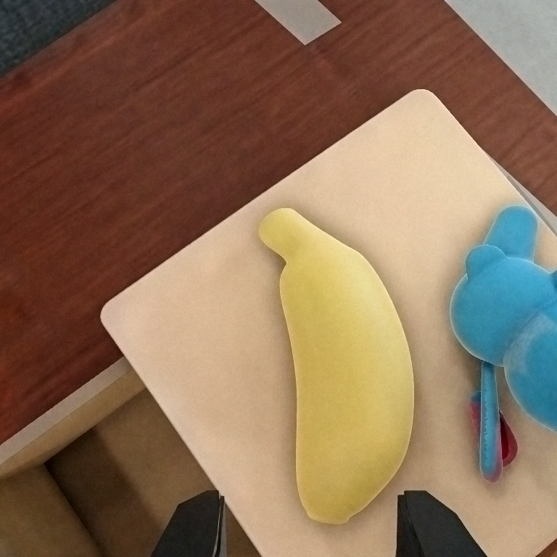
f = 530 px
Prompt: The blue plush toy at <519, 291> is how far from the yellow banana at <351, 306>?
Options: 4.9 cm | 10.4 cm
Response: 4.9 cm

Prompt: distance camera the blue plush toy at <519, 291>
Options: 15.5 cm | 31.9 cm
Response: 15.5 cm

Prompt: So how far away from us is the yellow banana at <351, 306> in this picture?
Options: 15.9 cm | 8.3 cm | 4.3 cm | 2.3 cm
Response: 15.9 cm

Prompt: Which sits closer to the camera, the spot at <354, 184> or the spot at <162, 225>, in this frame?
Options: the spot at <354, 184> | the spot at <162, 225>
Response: the spot at <354, 184>

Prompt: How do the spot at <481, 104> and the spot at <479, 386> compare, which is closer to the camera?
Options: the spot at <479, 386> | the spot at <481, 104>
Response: the spot at <479, 386>

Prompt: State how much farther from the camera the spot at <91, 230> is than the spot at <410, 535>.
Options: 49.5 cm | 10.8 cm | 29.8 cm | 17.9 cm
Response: 17.9 cm

